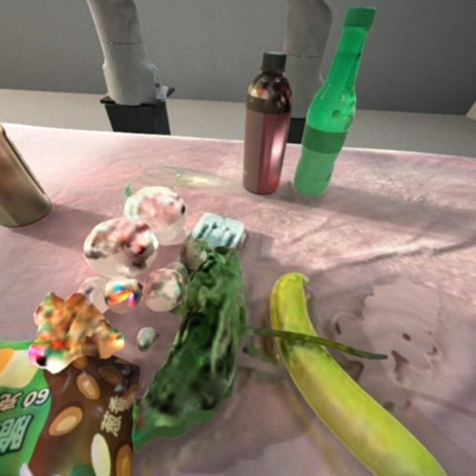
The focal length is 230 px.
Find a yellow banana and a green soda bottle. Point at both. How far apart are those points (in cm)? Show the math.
Yellow banana: pixel (335, 408), depth ≈ 16.0 cm
Green soda bottle: pixel (323, 151), depth ≈ 33.0 cm
Difference in the image plane ≈ 25.1 cm
Depth difference = 33.0 - 16.0 = 17.0 cm
Distance = √(difference in the image plane² + depth difference²) = √(25.1² + 17.0²) = 30.3 cm
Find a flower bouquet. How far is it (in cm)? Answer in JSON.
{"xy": [82, 324], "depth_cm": 17.5}
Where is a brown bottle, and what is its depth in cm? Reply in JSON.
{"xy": [264, 114], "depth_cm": 29.7}
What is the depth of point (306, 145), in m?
0.342
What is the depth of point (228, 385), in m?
0.173
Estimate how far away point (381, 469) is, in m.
0.144
